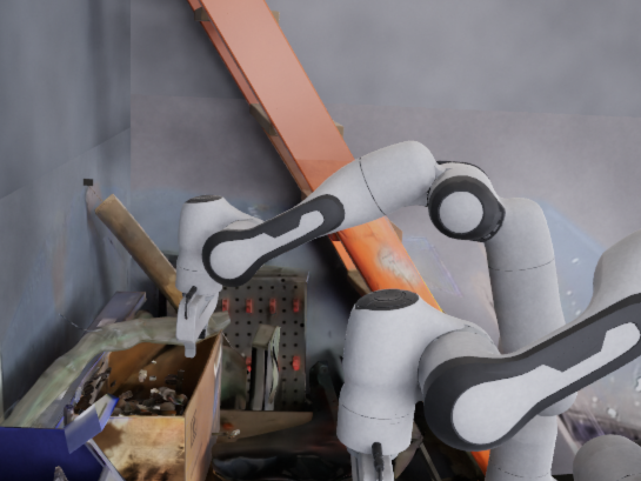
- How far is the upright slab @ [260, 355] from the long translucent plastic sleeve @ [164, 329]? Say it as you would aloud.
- thirty-five centimetres
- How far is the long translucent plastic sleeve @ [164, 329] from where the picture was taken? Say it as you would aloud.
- one hundred fifty-five centimetres
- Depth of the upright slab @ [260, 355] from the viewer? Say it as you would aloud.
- one hundred eighty-four centimetres
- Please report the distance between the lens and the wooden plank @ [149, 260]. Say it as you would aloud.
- one hundred eighty-six centimetres
